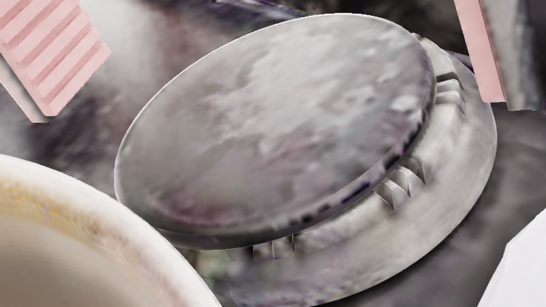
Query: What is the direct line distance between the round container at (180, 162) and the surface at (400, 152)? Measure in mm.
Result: 45 mm
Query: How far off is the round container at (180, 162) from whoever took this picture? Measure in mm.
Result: 155 mm
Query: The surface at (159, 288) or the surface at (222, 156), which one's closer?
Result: the surface at (159, 288)
